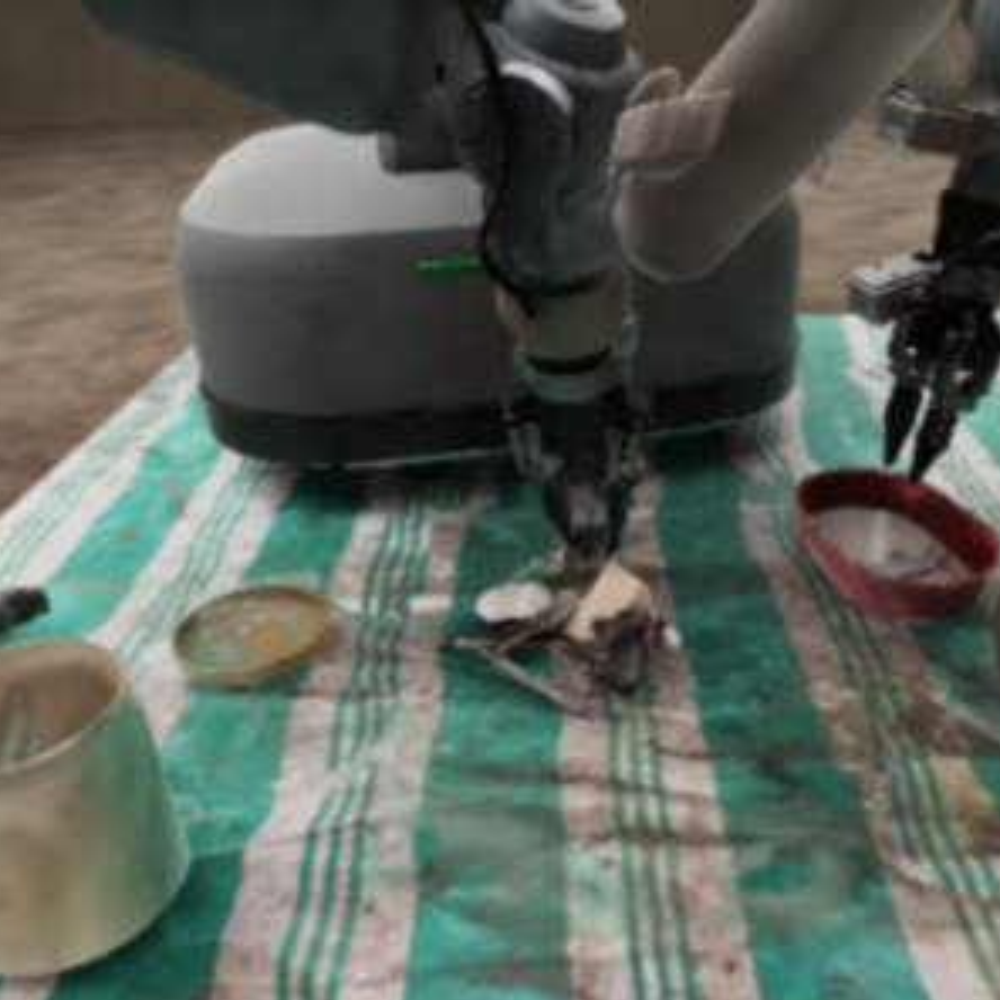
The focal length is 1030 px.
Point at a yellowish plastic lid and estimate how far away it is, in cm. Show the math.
Position in the image: (241, 643)
Opposite edges: (174, 655), (330, 616)
Size in pixels = sqrt((330 - 174)^2 + (655 - 616)^2) = 161 px
Actual size: about 11.1 cm
Distance from the camera = focal length * actual size / size in pixels = 1030 * 11.1 / 161 = 71.0 cm
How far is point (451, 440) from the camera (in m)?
0.894
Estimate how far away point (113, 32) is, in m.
0.482
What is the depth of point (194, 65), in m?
0.487
